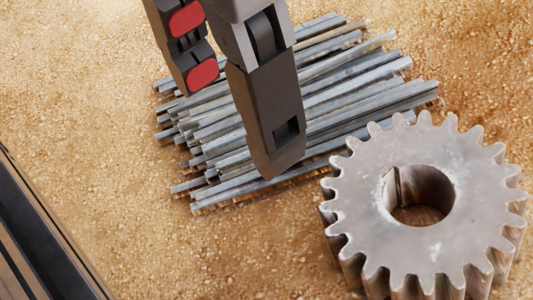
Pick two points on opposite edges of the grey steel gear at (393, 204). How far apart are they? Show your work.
Real span ~ 17.8 cm
Edges: (318, 204), (527, 204)
Apparent span = 527 - 318 = 209 px
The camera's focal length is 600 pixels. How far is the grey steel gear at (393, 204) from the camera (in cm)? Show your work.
Distance from the camera = focal length * real span / apparent span = 600 * 17.8 / 209 = 51.1 cm
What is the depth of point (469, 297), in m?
0.550
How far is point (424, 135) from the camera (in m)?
0.558
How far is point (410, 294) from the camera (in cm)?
53.8
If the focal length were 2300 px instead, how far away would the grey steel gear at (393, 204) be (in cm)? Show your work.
Distance from the camera = focal length * real span / apparent span = 2300 * 17.8 / 209 = 195.9 cm
